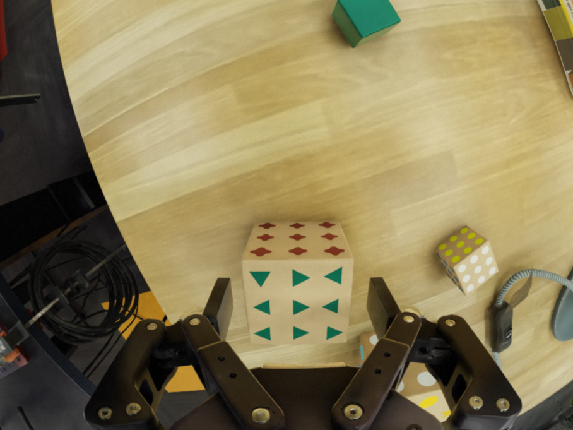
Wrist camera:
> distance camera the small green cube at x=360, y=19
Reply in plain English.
The camera sees the small green cube at x=360, y=19 at a depth of 122mm.
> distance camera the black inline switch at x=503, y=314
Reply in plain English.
The camera sees the black inline switch at x=503, y=314 at a depth of 192mm.
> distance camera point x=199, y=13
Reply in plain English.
The camera sees point x=199, y=13 at a depth of 144mm.
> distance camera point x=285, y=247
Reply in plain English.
The camera sees point x=285, y=247 at a depth of 148mm.
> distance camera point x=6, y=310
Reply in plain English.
The camera sees point x=6, y=310 at a depth of 188mm.
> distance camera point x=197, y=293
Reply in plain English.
The camera sees point x=197, y=293 at a depth of 204mm.
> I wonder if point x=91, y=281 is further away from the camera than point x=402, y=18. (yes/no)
yes
